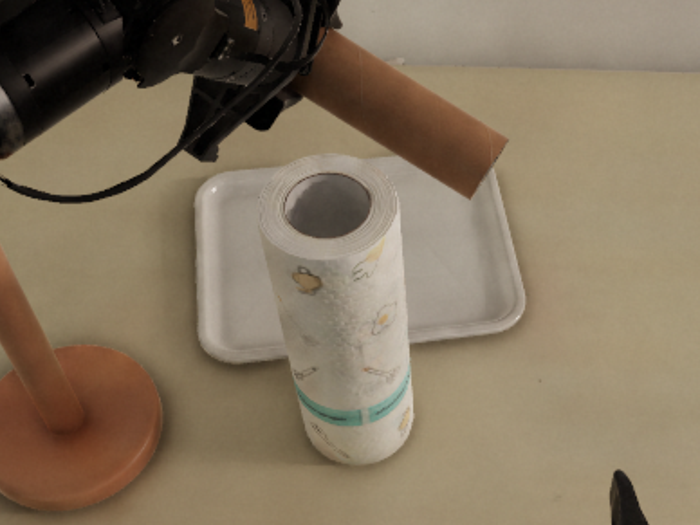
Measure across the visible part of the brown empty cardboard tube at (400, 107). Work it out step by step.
True size ≈ 4.9 cm
Edges: (378, 143), (417, 81)
Size in the image = √((417 − 378)² + (143 − 81)²) = 73 px
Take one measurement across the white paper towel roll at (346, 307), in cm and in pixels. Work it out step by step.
True size ≈ 7.9 cm
Edges: (281, 323), (405, 294)
Size in the image = √((405 − 281)² + (323 − 294)²) = 127 px
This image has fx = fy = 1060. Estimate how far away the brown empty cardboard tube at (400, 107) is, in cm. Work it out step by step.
Depth = focal length × true size ÷ size in the image = 1060 × 4.9 ÷ 73 = 71.2 cm
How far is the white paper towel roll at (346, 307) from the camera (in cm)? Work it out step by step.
Depth = focal length × true size ÷ size in the image = 1060 × 7.9 ÷ 127 = 65.9 cm
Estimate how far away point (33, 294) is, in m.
0.856
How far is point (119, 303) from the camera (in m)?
0.855
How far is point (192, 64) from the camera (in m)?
0.532
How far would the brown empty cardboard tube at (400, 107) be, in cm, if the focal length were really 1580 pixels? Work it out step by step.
Depth = focal length × true size ÷ size in the image = 1580 × 4.9 ÷ 73 = 106.1 cm
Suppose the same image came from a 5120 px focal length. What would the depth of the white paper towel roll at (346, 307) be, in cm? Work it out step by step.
Depth = focal length × true size ÷ size in the image = 5120 × 7.9 ÷ 127 = 318.5 cm
